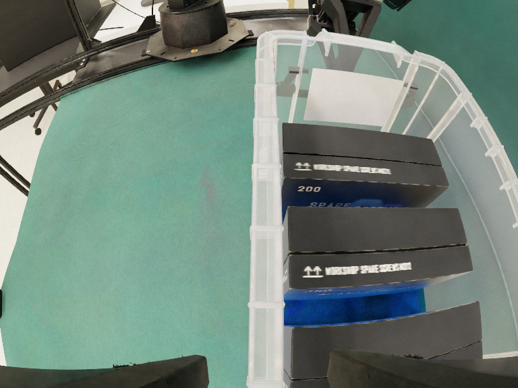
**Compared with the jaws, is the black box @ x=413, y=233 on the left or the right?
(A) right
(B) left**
A

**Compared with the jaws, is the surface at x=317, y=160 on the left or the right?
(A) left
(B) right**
B

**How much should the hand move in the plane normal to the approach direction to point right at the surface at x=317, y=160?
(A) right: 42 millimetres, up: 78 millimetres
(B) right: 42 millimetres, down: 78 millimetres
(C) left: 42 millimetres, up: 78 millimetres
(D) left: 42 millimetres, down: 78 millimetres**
A

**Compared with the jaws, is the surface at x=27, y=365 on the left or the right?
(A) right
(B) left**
B

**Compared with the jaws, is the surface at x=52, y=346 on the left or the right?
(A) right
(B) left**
B

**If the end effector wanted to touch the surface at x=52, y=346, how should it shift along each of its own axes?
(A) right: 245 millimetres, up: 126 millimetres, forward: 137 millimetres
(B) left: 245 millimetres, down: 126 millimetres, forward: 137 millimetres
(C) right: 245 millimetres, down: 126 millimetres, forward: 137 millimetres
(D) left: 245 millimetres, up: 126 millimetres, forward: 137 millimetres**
B

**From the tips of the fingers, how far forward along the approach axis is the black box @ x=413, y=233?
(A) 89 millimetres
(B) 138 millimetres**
A

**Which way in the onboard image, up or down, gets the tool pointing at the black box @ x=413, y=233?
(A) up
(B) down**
A

